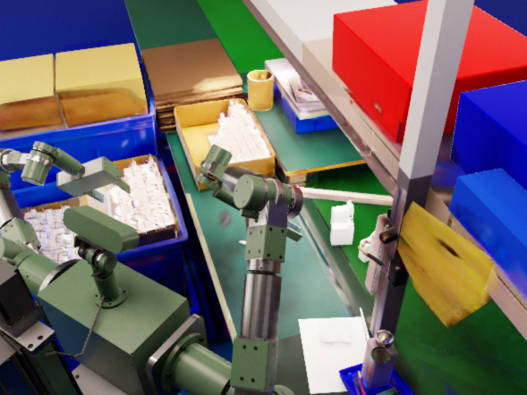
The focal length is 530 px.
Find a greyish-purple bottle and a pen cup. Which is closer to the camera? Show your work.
Greyish-purple bottle: at (380, 357), depth: about 102.8 cm
Pen cup: at (256, 79), depth: about 185.4 cm
Depths: 102.8 < 185.4
Closer to the camera: greyish-purple bottle
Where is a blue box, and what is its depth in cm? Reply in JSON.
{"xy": [521, 233], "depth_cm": 75.5}
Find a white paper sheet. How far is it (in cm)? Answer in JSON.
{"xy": [318, 362], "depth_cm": 120.2}
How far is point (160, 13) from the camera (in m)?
2.78
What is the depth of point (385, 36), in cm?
111.3
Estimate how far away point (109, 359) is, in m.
1.06
